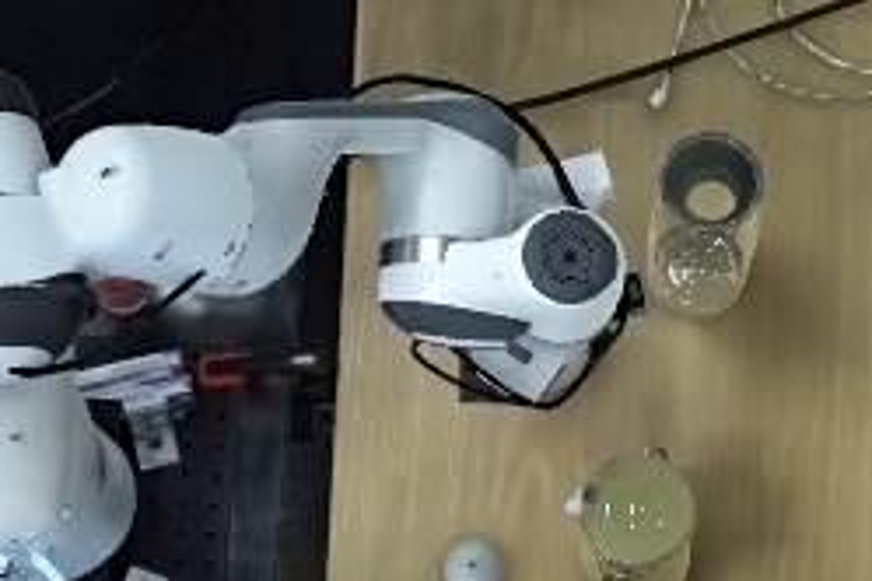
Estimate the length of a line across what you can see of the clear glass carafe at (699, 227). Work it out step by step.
Real size ≈ 8.8 cm
Edge pixels: (651, 227), (759, 227)
Size in the image = 759 − 651 = 108 px
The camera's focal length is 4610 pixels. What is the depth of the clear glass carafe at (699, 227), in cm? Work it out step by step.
Depth = focal length × real size / size in the image = 4610 × 8.8 / 108 = 375.6 cm
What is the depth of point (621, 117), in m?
3.924
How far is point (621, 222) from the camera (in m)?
3.904
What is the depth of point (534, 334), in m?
3.450
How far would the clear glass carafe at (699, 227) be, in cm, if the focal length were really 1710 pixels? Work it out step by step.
Depth = focal length × real size / size in the image = 1710 × 8.8 / 108 = 139.3 cm
